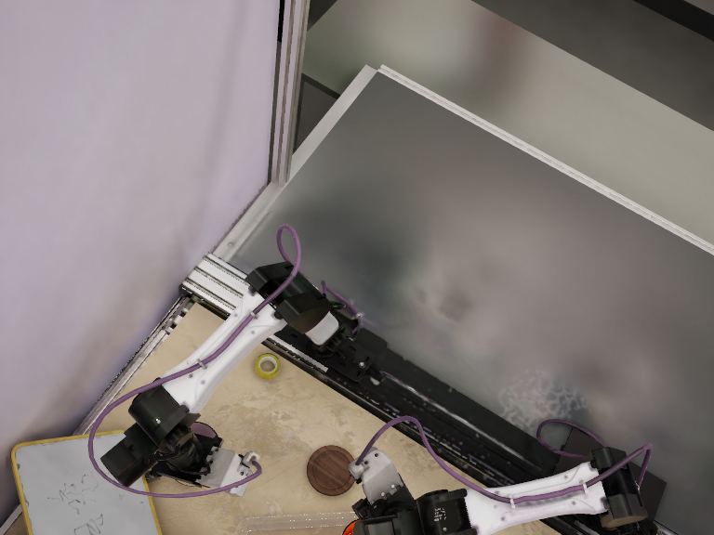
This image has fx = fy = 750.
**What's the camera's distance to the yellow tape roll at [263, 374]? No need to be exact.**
Close to 1.4 meters.

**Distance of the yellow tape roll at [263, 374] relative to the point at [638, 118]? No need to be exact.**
It's about 1.2 meters.

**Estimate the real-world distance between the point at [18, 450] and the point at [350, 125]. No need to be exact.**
Just about 1.0 meters.

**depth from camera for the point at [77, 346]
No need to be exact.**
1.2 meters, roughly.

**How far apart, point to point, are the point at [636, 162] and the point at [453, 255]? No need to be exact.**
Best guess: 0.6 meters.

